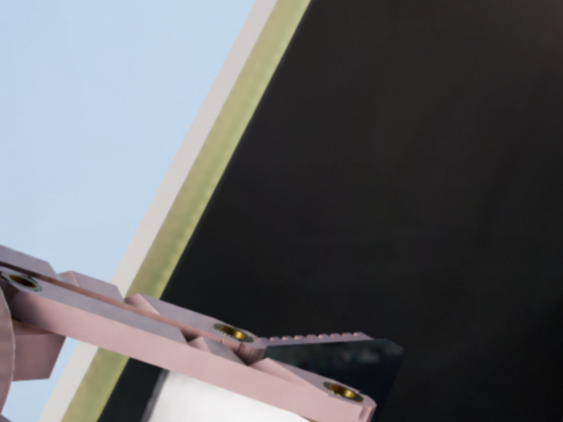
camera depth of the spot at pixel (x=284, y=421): 59 cm.
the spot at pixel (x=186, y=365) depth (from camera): 58 cm.
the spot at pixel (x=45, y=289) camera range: 58 cm.
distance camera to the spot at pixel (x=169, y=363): 58 cm.
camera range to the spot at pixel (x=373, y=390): 65 cm.
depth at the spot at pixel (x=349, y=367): 64 cm.
